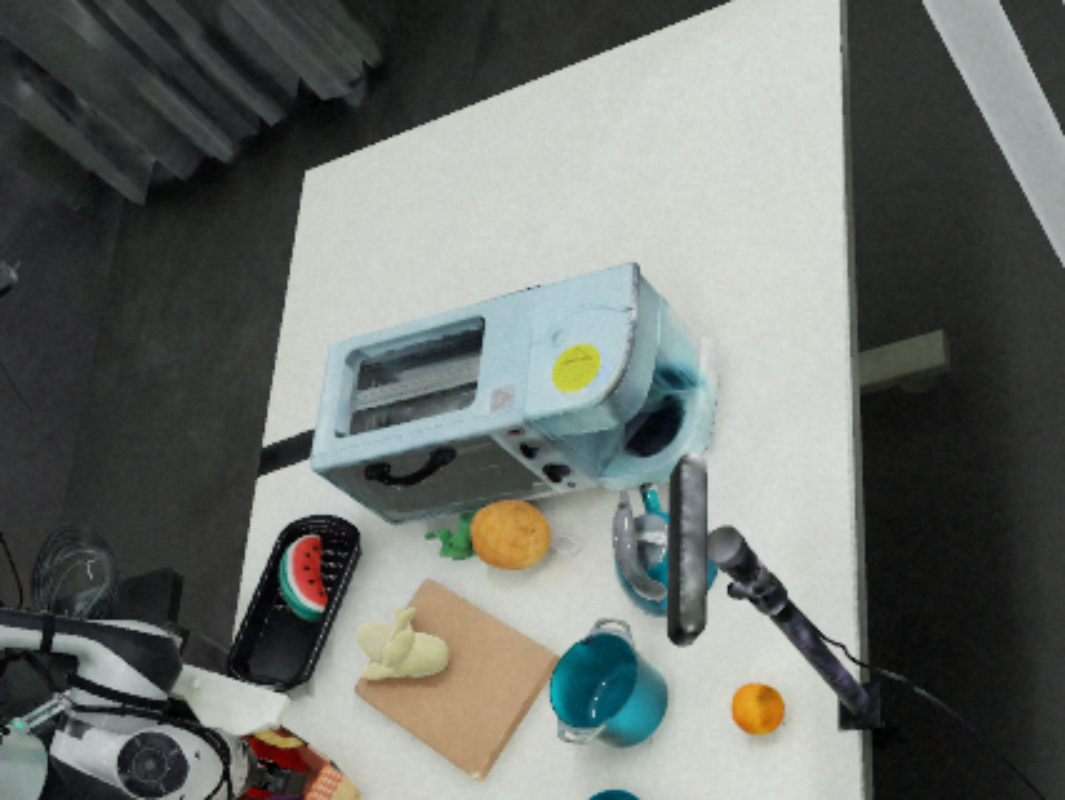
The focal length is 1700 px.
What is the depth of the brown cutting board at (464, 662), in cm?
204.5
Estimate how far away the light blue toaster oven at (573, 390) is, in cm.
206.7
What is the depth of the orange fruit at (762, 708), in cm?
182.6
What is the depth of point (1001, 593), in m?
2.63
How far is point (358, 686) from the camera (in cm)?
213.9
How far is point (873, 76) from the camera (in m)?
3.23
